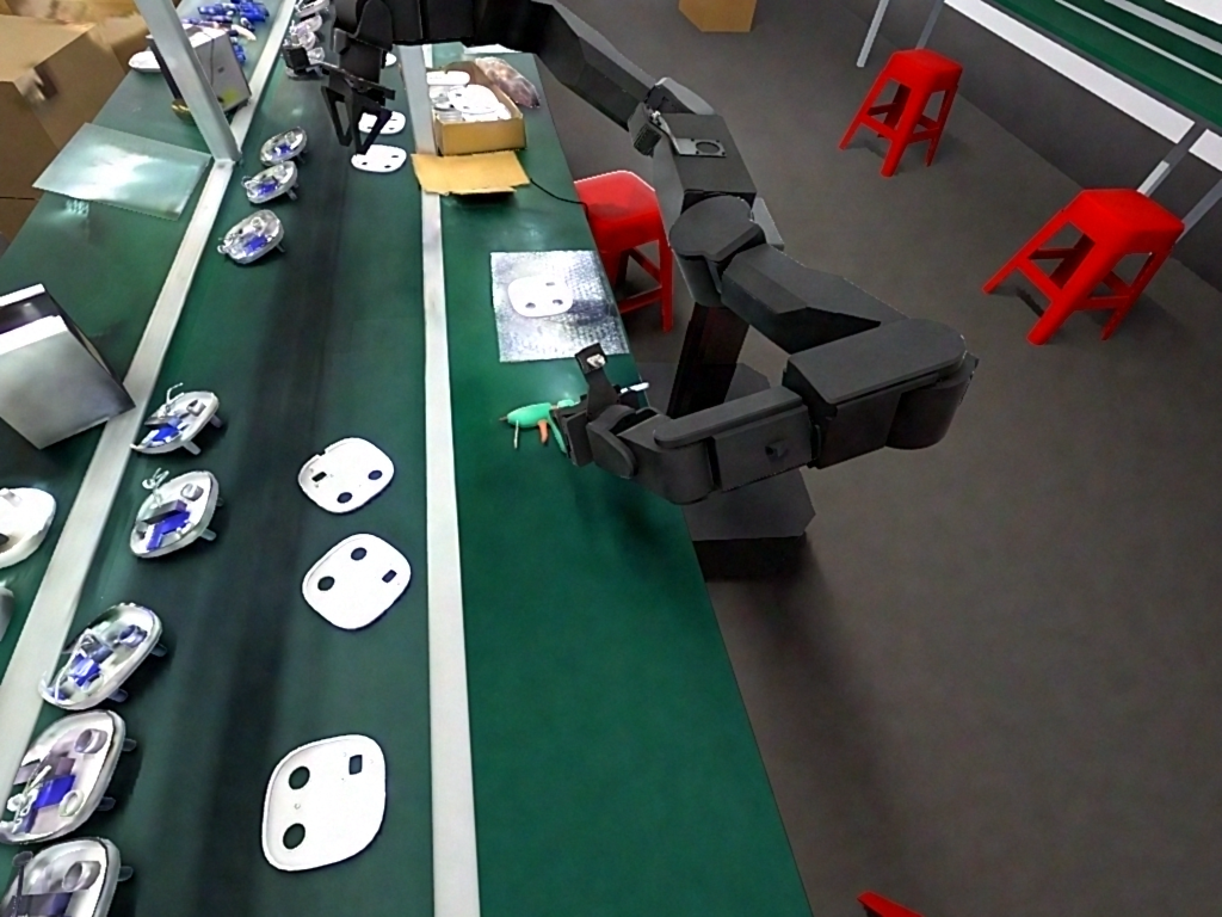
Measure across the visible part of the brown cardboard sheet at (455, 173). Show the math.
Physical span ~ 24.4 cm
Edges: (415, 175), (524, 171)
Span in pixels = sqrt((524 - 415)**2 + (175 - 171)**2) = 109 px
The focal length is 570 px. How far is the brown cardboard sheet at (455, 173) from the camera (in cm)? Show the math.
Distance from the camera = focal length * physical span / span in pixels = 570 * 24.4 / 109 = 127.6 cm
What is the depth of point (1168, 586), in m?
1.674
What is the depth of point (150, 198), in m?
1.125
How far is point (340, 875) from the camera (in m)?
0.533
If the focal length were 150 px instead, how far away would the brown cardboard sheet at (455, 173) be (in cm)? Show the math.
Distance from the camera = focal length * physical span / span in pixels = 150 * 24.4 / 109 = 33.6 cm
